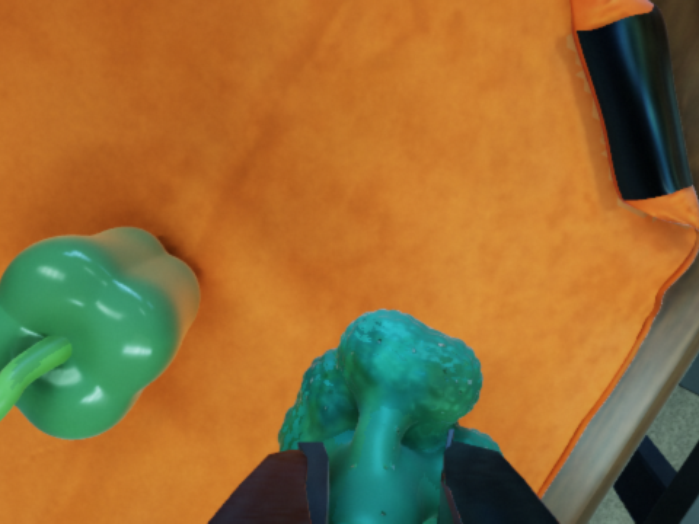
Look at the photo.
distance from camera to the spot at pixel (584, 171)? Measure in cm.
20.1 cm
From where the camera is, is the spot at pixel (251, 89) the more distant one compared to the green bell pepper located at (24, 344)?
yes
Depth reading at the spot at pixel (64, 253)? Measure in cm.
15.9 cm
Taking depth into account, what's the distance between the green bell pepper located at (24, 344) and the spot at pixel (251, 89)? Measure in cm.
9.0 cm
Is it the case that the spot at pixel (389, 112) is closer to the camera than the spot at pixel (130, 511)?
yes
What's the camera's distance to the spot at pixel (238, 396)? Measure in cm.
22.2 cm
What's the camera depth reading for the spot at pixel (50, 83)? Measure in cm.
20.2 cm
What distance is there between the spot at pixel (389, 112) and the spot at pixel (584, 171)? Measure in cm.
5.9 cm
